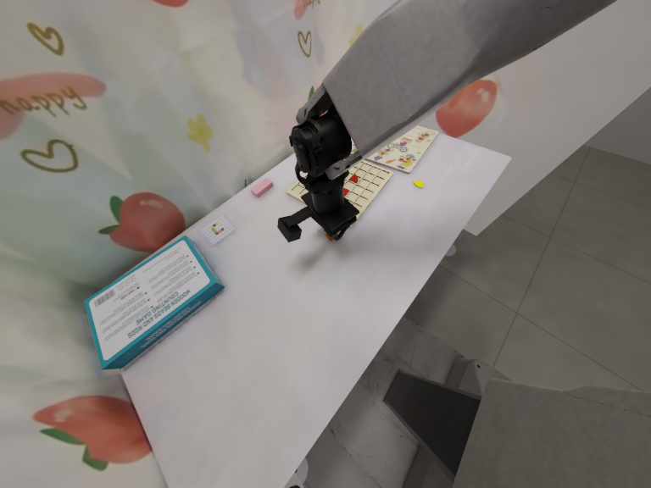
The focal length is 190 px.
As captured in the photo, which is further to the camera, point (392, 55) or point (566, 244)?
point (566, 244)

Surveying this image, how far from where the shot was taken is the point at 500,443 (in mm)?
212

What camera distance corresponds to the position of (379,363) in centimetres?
75.4

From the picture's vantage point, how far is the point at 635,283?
1.046 m

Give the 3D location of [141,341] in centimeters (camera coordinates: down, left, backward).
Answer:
(17.7, 33.4, -35.1)

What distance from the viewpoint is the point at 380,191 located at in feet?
1.700

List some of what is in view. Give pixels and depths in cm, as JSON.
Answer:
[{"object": "puzzle board", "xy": [421, 146], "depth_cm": 58.7}, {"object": "white pattern card", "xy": [210, 231], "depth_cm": 49.6}, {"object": "teal game box", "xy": [147, 317], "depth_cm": 36.7}]

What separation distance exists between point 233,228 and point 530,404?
578mm

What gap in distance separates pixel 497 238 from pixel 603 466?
56.32 inches

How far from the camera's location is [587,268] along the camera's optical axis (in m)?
1.103

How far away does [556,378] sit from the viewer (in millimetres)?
878

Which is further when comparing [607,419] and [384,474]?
[384,474]

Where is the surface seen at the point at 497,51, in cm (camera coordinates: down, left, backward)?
(-16.2, -14.5, -16.3)

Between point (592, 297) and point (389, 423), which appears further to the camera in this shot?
point (592, 297)

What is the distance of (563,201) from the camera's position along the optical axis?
4.370 feet

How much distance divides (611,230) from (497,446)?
1892mm

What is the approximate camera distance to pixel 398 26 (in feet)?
0.541

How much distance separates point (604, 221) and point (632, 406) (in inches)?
75.59
